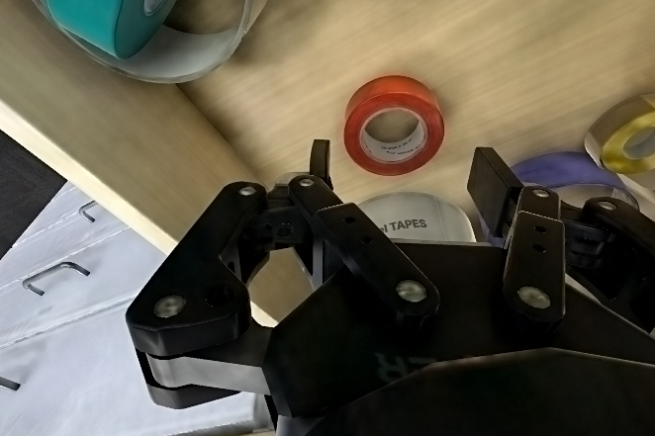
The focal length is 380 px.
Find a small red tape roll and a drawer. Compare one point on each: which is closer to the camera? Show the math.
Small red tape roll: at (380, 92), depth ≈ 18.7 cm
Drawer: at (46, 245), depth ≈ 69.1 cm
Comparison: 18.7 < 69.1
Answer: small red tape roll
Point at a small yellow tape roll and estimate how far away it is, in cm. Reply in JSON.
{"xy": [637, 133], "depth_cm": 21.7}
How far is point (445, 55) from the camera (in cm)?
19.2
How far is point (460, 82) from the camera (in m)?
0.201
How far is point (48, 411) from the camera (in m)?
0.343
